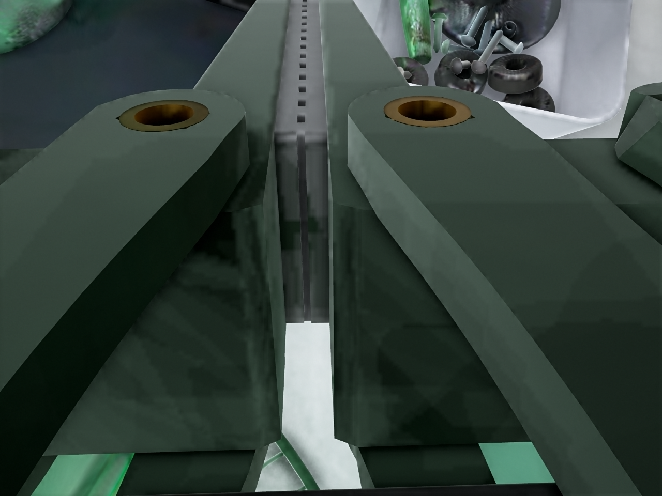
- In the photo, does the metal screw seen at (x=469, y=40) appear to the left of the hand? (yes/no)
- No.
- Quick one: depth of the metal screw seen at (x=469, y=40)?
- ~0.216 meters.
- how far do the fingers have to go forward to get to point (x=533, y=33)
- ~0.113 meters.
- Which would be closer to the fingertips, point (x=617, y=61) or point (x=77, y=0)?
- Point (x=617, y=61).
- If I wanted my jaws lined up with point (x=533, y=33), how far would I slide sideways?
- 0.083 meters right.
